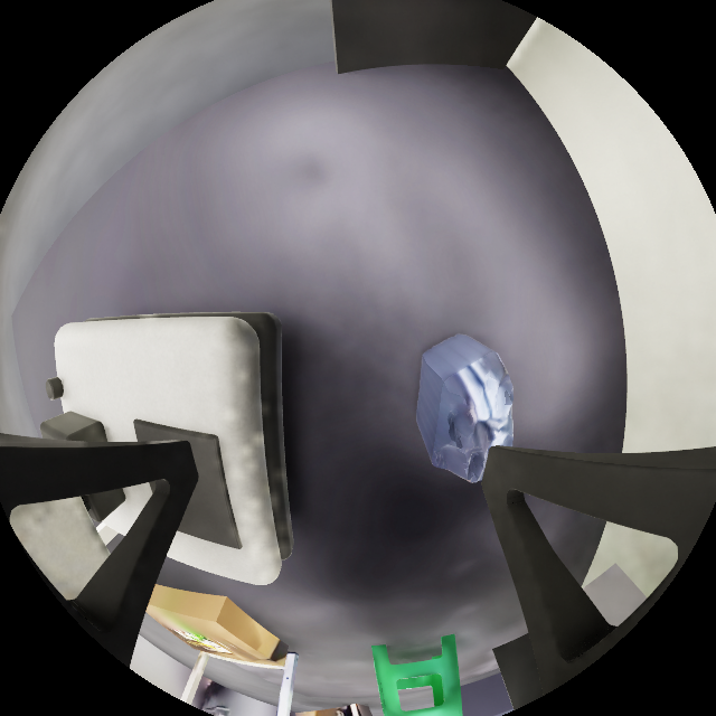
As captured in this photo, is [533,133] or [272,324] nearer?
[272,324]

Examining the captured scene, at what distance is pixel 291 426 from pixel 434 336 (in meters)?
0.319

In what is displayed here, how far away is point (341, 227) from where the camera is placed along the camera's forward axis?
438 mm

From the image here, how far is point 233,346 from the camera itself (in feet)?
0.891

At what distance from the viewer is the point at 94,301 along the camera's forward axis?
1.473 ft

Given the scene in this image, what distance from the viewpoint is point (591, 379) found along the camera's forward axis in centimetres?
48.1

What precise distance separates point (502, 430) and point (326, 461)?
13.35 inches

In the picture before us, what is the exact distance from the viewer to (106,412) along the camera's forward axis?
27.5cm

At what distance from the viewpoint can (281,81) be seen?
373mm

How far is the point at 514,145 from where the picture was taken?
15.78 inches

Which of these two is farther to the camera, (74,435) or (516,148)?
(516,148)

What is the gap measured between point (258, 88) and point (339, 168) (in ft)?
1.189

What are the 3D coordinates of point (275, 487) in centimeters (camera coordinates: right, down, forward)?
(-13.5, 21.2, 38.7)

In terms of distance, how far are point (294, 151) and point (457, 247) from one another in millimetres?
377

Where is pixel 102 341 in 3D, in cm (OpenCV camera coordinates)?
(-37.4, -2.4, 26.1)

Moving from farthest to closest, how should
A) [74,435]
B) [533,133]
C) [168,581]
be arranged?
[168,581] → [533,133] → [74,435]

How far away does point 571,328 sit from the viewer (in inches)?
18.22
